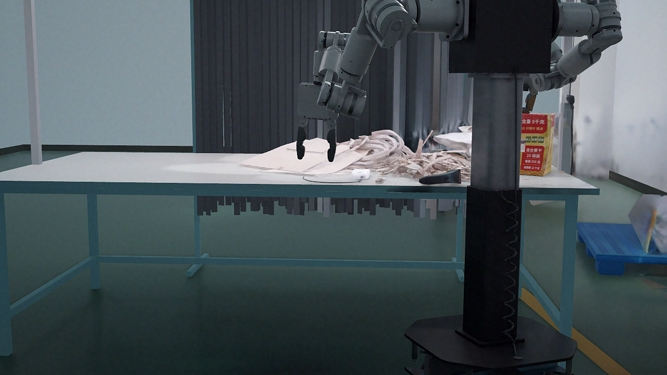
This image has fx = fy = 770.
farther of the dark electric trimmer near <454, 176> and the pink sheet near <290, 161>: pink sheet
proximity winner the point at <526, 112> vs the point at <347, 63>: point at <347, 63>
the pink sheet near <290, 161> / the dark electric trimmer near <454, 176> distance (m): 0.81
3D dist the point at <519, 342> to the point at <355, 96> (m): 1.00
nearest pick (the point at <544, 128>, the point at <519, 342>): point at <519, 342>
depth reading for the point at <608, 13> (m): 2.60
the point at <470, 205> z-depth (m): 2.61
